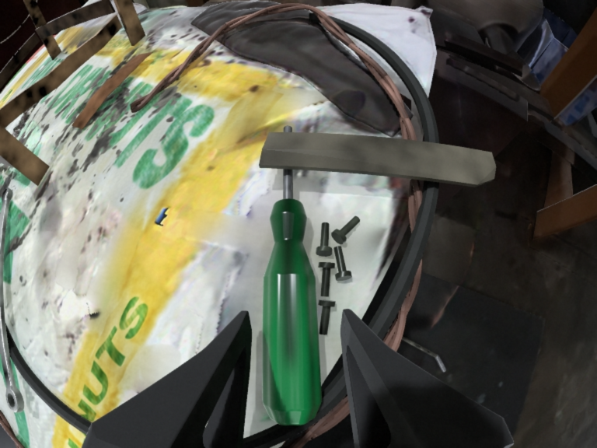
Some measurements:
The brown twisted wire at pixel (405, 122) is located 5.0 in from the end effector's fingertips.
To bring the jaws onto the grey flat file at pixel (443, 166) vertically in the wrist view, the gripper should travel 2.2 in up.
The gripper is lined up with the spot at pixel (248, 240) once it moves 0.9 in to the left and 0.7 in up.
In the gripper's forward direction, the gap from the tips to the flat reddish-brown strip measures 5.0 in.
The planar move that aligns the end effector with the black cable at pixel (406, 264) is 2.1 in to the right and 0.5 in up.
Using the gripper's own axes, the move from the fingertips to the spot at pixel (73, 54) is 7.7 in to the left, 6.2 in up and 4.5 in forward.
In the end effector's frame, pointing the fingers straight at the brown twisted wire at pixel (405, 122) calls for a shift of 2.6 in to the right and 3.0 in up.
